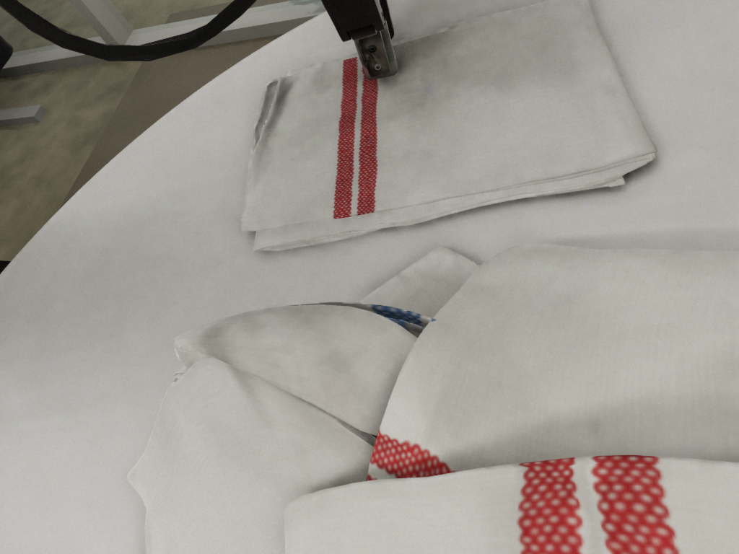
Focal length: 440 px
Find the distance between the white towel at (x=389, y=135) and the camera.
Looks like 0.269 m.
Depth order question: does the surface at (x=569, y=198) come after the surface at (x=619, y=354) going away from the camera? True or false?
True
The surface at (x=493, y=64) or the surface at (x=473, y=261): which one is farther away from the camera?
The surface at (x=493, y=64) is deeper.
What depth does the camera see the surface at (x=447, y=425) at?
Looks like 0.111 m.
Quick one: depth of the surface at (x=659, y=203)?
Close to 0.208 m.
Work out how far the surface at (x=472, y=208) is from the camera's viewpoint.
Approximately 0.236 m.
